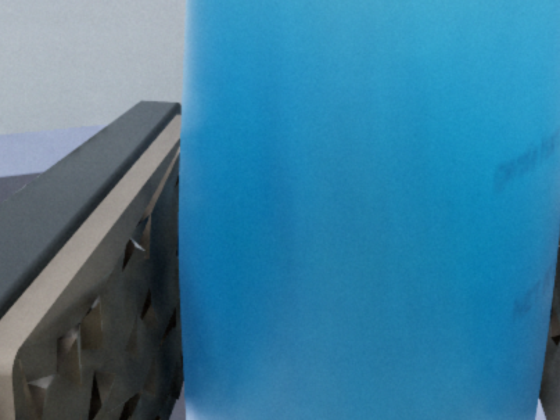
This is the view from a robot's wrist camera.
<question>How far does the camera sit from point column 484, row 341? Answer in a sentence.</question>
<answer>The depth is 6 centimetres.</answer>
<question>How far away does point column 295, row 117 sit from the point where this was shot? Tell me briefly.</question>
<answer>Estimated at 5 centimetres.</answer>
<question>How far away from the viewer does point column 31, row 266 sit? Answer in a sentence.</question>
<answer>The camera is 5 centimetres from point column 31, row 266.</answer>
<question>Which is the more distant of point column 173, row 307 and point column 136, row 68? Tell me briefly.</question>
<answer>Probably point column 136, row 68.</answer>
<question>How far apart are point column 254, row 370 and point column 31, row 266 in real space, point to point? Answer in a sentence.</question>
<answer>It comes to 2 centimetres.</answer>
